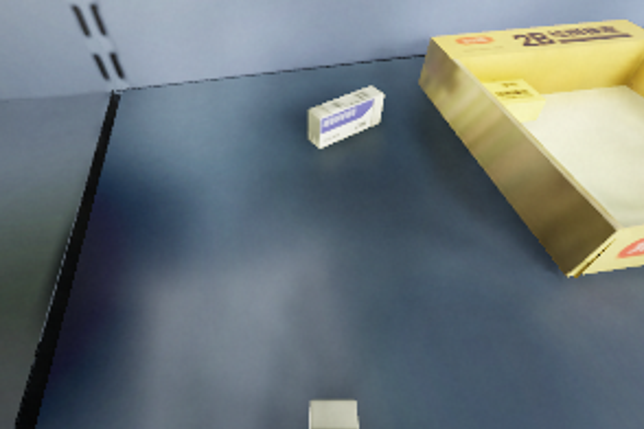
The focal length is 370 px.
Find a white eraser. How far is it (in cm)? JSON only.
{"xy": [360, 117], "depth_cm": 19.1}
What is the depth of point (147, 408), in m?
0.109
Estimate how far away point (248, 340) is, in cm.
12.3
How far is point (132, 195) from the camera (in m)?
0.168
